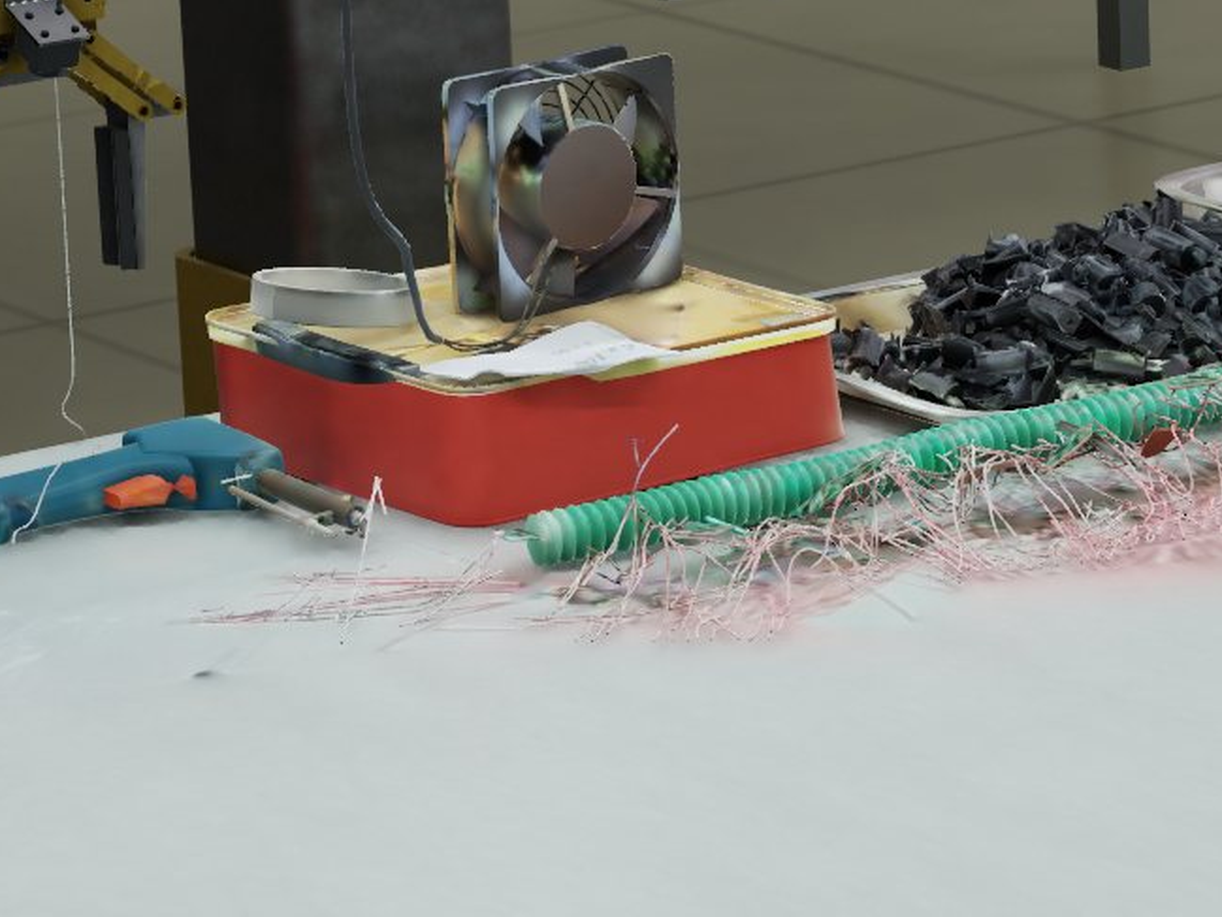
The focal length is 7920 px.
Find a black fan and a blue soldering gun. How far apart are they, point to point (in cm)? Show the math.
Black fan: pixel (635, 189), depth: about 396.8 cm
Blue soldering gun: pixel (177, 452), depth: about 383.3 cm
Offset in the image plane: about 25.6 cm
Depth offset = 396.8 - 383.3 = 13.5 cm
Straight-line distance = sqrt(offset in the image plane^2 + depth offset^2) = sqrt(25.6^2 + 13.5^2) = 28.9 cm
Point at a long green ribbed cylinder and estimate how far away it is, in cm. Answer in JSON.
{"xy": [633, 526], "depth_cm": 372.2}
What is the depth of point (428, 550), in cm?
375.4
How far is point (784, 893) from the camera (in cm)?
322.2
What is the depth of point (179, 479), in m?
3.829
